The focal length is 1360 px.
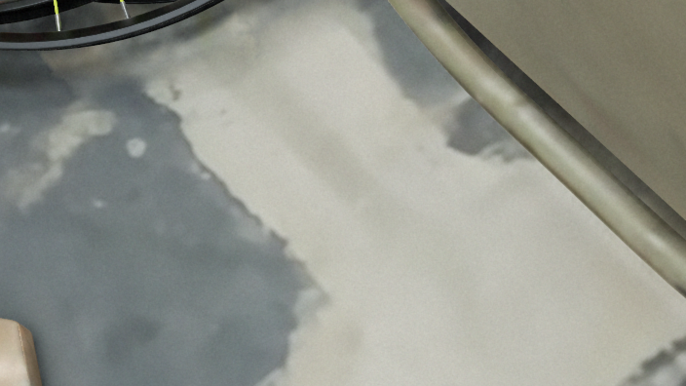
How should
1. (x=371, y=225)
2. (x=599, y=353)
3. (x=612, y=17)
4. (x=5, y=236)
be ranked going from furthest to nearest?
(x=5, y=236), (x=371, y=225), (x=599, y=353), (x=612, y=17)

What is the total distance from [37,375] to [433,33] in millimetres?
338

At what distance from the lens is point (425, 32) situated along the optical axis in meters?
0.86

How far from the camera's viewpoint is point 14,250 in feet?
3.09

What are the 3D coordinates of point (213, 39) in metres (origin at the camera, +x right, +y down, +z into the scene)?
(-0.092, -0.109, 0.970)

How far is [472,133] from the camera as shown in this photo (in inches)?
34.73

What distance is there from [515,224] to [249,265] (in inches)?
6.84

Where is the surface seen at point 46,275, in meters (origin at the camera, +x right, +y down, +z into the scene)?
(-0.203, 0.056, 0.925)

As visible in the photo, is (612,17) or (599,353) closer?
(612,17)

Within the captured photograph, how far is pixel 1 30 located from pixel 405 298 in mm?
398

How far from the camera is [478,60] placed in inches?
33.67

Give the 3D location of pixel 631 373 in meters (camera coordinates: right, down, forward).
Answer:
(0.166, 0.104, 0.789)

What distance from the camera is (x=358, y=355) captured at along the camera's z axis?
839 mm

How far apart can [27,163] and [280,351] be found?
25.0 centimetres

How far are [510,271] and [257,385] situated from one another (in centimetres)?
17.1

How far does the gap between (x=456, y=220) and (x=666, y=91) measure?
1.086ft

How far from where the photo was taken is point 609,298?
31.93 inches

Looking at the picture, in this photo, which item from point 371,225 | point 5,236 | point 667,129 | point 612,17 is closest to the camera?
point 612,17

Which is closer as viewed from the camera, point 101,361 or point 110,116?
point 101,361

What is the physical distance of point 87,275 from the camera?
0.92m

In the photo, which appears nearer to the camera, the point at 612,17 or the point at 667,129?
the point at 612,17

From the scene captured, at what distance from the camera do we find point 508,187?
33.82 inches

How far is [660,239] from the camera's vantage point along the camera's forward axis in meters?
0.77
